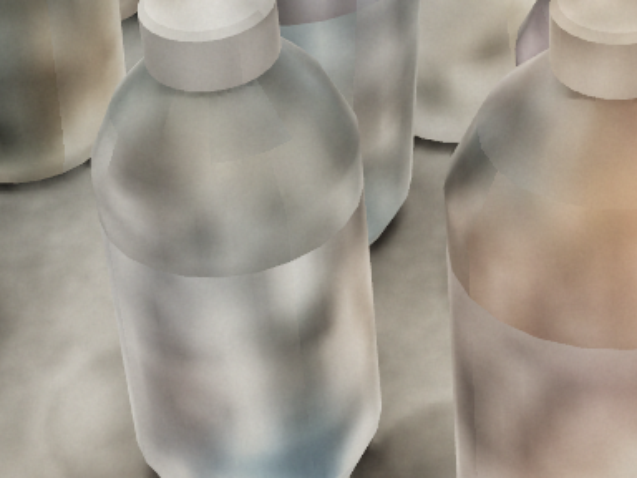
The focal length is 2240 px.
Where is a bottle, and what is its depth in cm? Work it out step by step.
Pixel: (251, 110)
Opposite edges: (104, 250), (368, 229)
Size in the image = √((368 - 104)² + (250 - 229)²) = 265 px
Real size ≈ 7.5 cm
Depth = focal length × real size / size in the image = 2240 × 7.5 / 265 = 63.4 cm
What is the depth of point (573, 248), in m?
0.551
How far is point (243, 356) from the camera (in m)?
0.635
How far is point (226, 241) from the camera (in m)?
0.610
